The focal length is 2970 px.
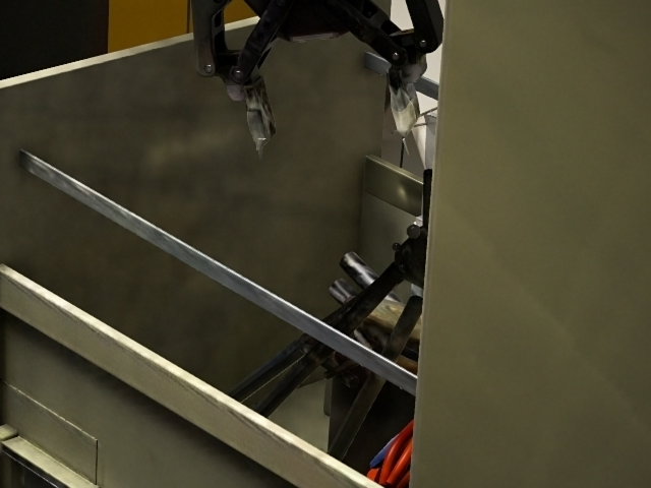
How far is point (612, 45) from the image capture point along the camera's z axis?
55.55 inches

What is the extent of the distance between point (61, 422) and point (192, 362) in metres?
0.184

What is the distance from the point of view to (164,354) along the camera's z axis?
2048mm

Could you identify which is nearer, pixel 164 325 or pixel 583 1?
pixel 583 1

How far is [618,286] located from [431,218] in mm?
132

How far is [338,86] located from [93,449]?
13.49 inches

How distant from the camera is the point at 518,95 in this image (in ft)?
4.818

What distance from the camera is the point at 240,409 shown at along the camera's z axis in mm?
1751

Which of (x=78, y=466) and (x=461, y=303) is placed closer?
(x=461, y=303)

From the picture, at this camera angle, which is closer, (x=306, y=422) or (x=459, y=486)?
(x=459, y=486)

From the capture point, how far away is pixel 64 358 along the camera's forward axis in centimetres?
188.7

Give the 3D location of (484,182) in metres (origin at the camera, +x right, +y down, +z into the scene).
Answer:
(0.081, -0.031, 1.503)

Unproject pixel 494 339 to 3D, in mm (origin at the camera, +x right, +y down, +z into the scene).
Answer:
(87, 49, 1525)

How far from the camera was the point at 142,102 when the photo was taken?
6.407 feet

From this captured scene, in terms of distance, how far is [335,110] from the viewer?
6.821ft

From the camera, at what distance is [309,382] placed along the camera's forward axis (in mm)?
2159

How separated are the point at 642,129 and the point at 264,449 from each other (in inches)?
16.44
